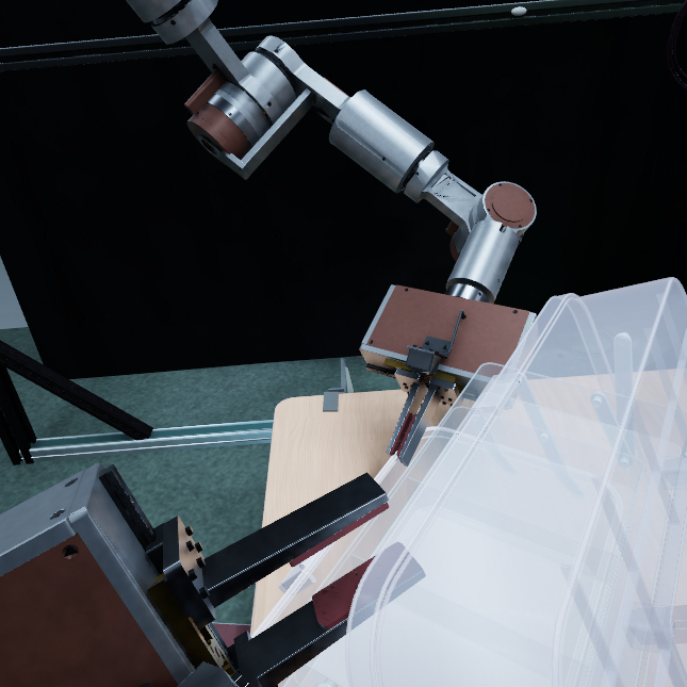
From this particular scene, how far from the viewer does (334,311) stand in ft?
6.298

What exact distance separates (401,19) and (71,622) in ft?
3.944

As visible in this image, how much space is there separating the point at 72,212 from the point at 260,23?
769 mm

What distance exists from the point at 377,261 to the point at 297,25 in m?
0.807

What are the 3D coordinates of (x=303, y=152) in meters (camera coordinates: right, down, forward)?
(-0.117, -0.552, 1.671)

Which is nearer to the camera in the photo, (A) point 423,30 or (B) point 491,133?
(A) point 423,30

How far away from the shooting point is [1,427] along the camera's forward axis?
1582 mm

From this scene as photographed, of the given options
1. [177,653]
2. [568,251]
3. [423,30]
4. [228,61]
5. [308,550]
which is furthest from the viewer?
[568,251]

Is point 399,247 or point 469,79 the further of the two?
point 399,247

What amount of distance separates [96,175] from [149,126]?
228mm

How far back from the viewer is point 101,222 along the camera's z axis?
1.757 metres

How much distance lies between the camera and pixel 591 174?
1.688 m

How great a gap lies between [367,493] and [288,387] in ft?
5.468

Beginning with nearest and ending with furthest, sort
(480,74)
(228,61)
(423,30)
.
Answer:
(228,61), (423,30), (480,74)

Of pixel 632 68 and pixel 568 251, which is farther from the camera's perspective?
pixel 568 251

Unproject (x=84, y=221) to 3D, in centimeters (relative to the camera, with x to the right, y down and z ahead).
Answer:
(-77.8, -36.9, 174.1)

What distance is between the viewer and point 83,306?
1.866 metres

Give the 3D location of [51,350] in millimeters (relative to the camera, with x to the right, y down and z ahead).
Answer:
(-984, 25, 1961)

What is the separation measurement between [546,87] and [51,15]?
1.321m

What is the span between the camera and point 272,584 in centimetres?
53.8

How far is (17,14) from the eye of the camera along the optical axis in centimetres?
146.2

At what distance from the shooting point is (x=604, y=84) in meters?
1.576

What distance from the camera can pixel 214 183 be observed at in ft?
5.511
